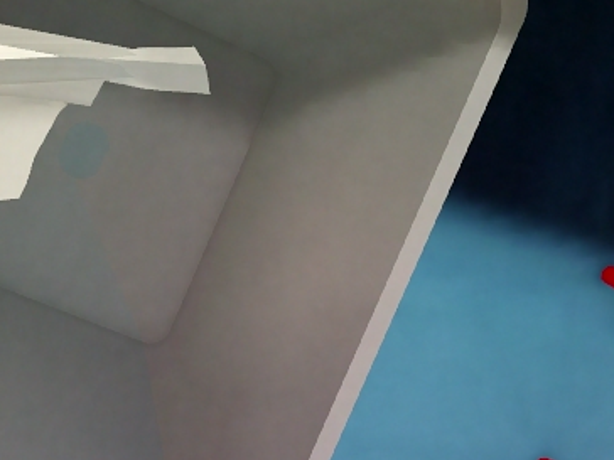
Q1. Check whether the distance from the camera to the surface at (31, 216) is below 50 inches.
A1. yes

Q2. distance from camera to the surface at (282, 351)? Roughly is fine. Spell it out.
A2. twenty-two inches

Q3. Distance between the surface at (171, 364) and the surface at (31, 216) please
Roughly is fine. Spell it out.
A3. nine inches

